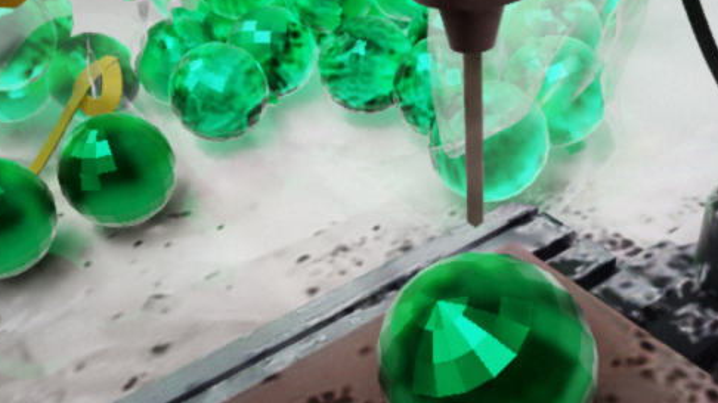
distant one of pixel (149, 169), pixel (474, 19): pixel (149, 169)
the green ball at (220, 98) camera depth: 14in
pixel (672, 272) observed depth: 10in
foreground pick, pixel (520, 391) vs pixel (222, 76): pixel (520, 391)
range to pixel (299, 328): 9in
